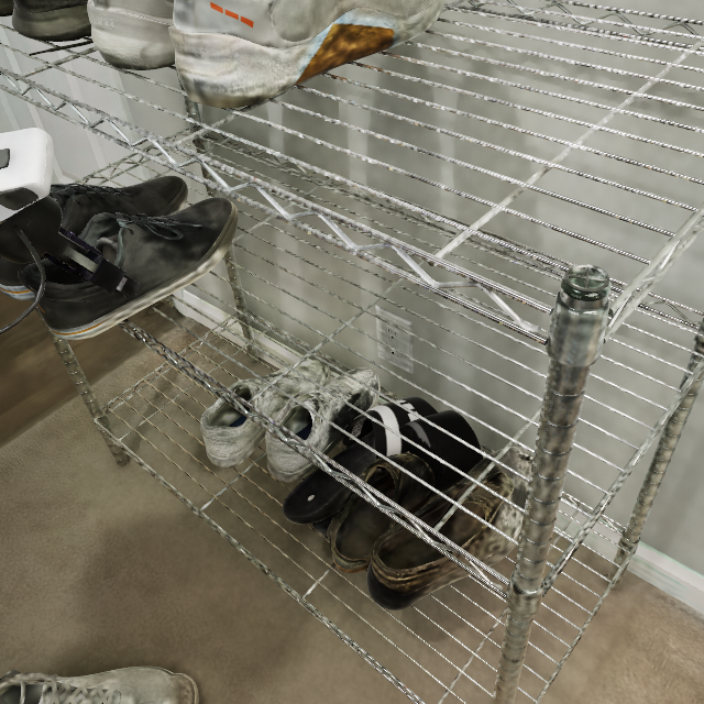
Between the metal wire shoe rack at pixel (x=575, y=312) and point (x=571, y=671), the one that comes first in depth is the metal wire shoe rack at pixel (x=575, y=312).
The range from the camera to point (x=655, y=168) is 16.3 inches.
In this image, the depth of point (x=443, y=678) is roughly 40.8 inches.
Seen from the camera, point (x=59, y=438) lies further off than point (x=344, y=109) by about 18.6 inches.
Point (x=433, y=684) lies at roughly 40.6 inches from the camera.
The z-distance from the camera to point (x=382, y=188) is 40.2 inches.
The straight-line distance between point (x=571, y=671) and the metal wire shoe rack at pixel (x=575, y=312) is 35.5 inches.
